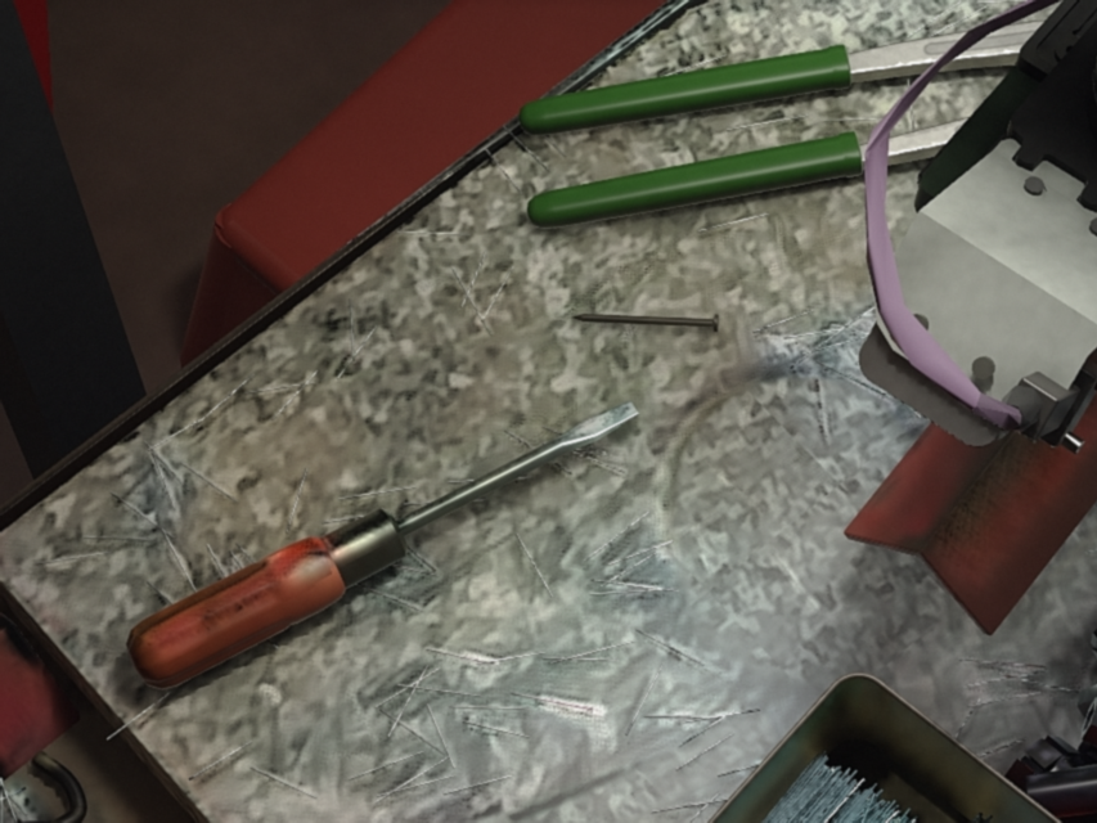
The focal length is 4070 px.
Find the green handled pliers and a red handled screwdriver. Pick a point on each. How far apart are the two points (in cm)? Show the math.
Green handled pliers: at (692, 90), depth ≈ 121.1 cm
Red handled screwdriver: at (313, 576), depth ≈ 113.8 cm
Offset in the image plane ≈ 17.7 cm
Depth offset = 121.1 − 113.8 = 7.3 cm
Distance = √(offset in the image plane² + depth offset²) = √(17.7² + 7.3²) = 19.1 cm
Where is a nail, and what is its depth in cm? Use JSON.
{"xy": [601, 318], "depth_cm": 118.8}
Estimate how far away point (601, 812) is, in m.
1.13
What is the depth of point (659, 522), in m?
1.16
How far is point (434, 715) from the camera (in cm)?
114.1
